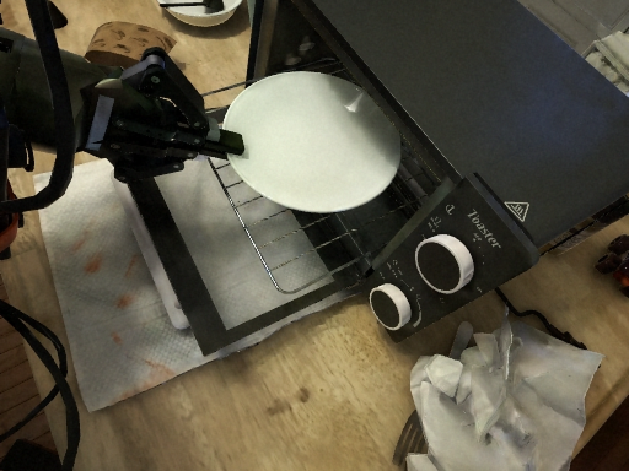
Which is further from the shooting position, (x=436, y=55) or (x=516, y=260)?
(x=436, y=55)

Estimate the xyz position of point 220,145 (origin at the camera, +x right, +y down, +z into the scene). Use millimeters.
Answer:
(-82, -79, 311)

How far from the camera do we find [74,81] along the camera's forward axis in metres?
0.227

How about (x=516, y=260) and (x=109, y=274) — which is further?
(x=109, y=274)

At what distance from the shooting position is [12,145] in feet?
0.586

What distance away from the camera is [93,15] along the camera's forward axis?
1.792 feet

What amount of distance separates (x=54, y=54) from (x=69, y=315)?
31.9 cm

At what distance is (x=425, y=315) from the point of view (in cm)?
31.0

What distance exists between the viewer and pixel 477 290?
0.254 meters

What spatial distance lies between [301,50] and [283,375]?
1.191 feet

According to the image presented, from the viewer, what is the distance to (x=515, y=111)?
274 mm

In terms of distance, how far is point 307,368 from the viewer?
36.0cm

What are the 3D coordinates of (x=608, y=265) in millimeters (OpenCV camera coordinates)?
(376, 38, 455)

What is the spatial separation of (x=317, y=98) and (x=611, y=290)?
0.450 metres

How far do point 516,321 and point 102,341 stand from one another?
0.447 m

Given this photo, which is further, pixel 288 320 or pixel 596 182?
pixel 288 320

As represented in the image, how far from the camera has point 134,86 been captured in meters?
0.249
